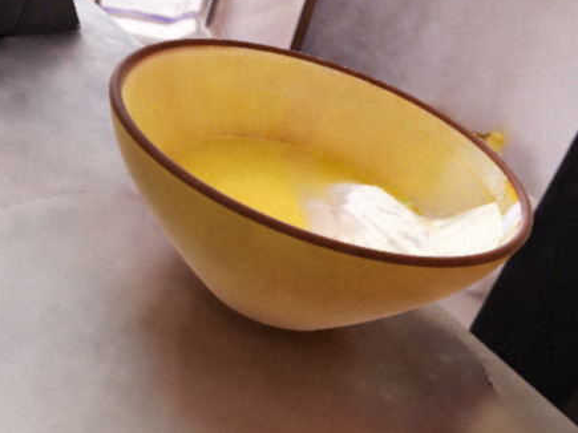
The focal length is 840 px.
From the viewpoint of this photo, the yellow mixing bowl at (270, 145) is 17 inches away.
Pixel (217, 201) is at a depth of 11 inches.
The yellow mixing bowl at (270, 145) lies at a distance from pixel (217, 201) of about 6 inches.
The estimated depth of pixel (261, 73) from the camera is 17 inches.
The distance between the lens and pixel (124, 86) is 14 inches.
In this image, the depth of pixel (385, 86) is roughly 17 inches.
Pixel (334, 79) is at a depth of 18 inches.
